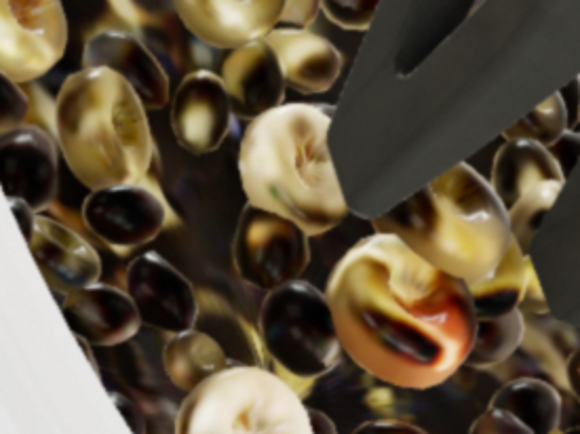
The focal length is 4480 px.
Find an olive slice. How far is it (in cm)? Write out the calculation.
Location: (391, 283)
Opposite edges: (332, 271), (465, 357)
Size in the image = sqrt((465 - 332)^2 + (357 - 271)^2) = 158 px
Actual size: about 1.7 cm
Depth = focal length * actual size / size in the image = 4480 * 1.7 / 158 = 48.2 cm
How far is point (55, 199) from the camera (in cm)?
50.1
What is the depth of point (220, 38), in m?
0.518
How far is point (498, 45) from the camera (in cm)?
46.2
